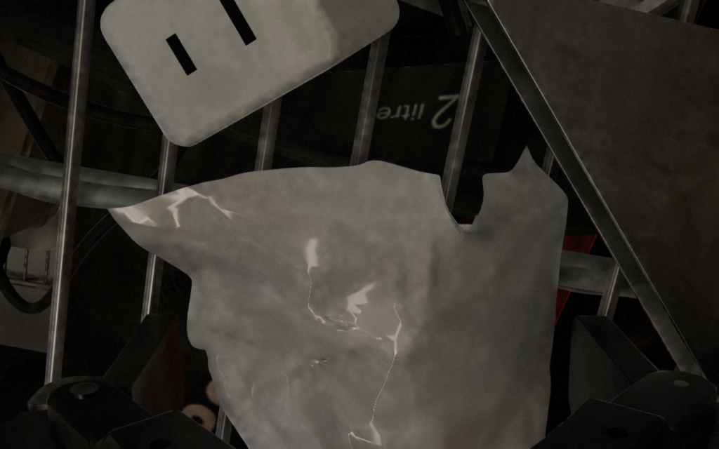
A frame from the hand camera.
how far away is point 302,149 from the camera in this shot About 10.6 inches from the camera.
Can you tell how far the white packet at 345,346 is from the camera? 6.1 inches or so.
Pick the nearer of point 89,41 and point 649,156. Point 649,156 is closer to the camera.
Less than 2.3 inches between the lens and point 163,81? (yes/no) No
How far apart are point 163,81 and the white packet at 345,346 in real space, point to point? About 2.2 inches.
Where along the depth axis is point 142,38, counting from the camera? Estimated at 5.6 inches.
